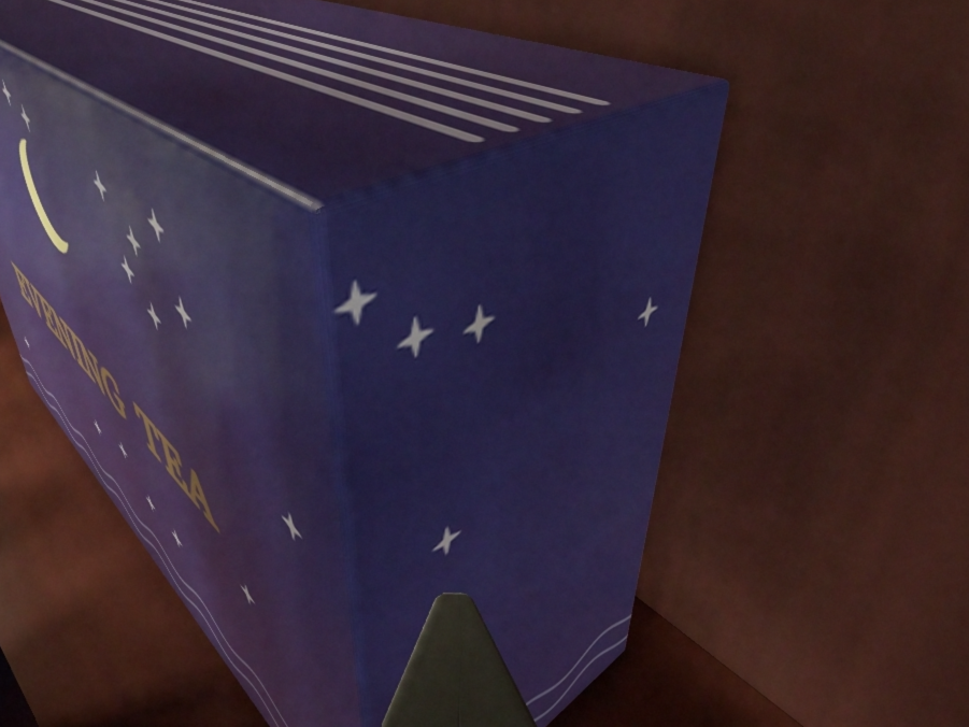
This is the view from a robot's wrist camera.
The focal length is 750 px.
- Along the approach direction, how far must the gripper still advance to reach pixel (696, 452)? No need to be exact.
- 16 cm.
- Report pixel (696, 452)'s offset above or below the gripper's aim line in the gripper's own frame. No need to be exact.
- 7 cm down.
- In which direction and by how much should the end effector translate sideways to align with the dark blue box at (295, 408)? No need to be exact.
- 3 cm to the left.
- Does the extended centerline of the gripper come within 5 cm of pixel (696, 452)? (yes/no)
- No.
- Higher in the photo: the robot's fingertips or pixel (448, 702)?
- The robot's fingertips.
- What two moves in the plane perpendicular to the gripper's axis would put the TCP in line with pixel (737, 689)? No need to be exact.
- 11 cm to the right, 17 cm down.
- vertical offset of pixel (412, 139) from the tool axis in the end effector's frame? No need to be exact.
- 5 cm up.
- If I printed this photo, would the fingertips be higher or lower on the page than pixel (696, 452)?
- Lower.
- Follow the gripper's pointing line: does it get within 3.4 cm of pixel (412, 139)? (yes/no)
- No.
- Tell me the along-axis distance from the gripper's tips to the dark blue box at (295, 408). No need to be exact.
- 6 cm.
